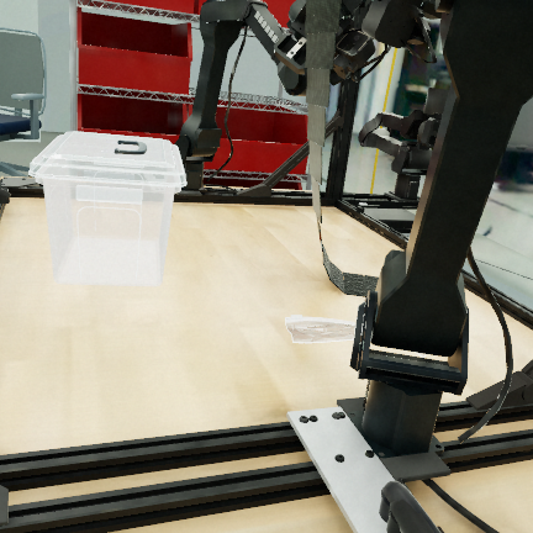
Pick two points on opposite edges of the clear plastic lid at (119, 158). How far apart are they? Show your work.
Physical span ≈ 18.5 cm
Endpoints: (39, 153), (182, 163)
Apparent span = sqrt((182 - 39)^2 + (163 - 153)^2) = 143 px
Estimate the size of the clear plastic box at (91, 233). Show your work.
Physical span ≈ 15.1 cm
Endpoints: (48, 231), (167, 239)
Apparent span = sqrt((167 - 48)^2 + (239 - 231)^2) = 119 px
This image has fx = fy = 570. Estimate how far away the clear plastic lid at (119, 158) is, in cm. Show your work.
Depth = focal length * physical span / apparent span = 570 * 18.5 / 143 = 73.7 cm
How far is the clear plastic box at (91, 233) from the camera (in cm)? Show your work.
Depth = focal length * physical span / apparent span = 570 * 15.1 / 119 = 72.3 cm
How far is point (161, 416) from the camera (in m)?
0.52
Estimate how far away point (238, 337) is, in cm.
69.1
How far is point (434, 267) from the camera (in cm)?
42.6
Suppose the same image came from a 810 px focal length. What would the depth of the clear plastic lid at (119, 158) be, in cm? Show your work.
Depth = focal length * physical span / apparent span = 810 * 18.5 / 143 = 104.8 cm
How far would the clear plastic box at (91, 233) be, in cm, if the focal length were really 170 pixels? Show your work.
Depth = focal length * physical span / apparent span = 170 * 15.1 / 119 = 21.6 cm
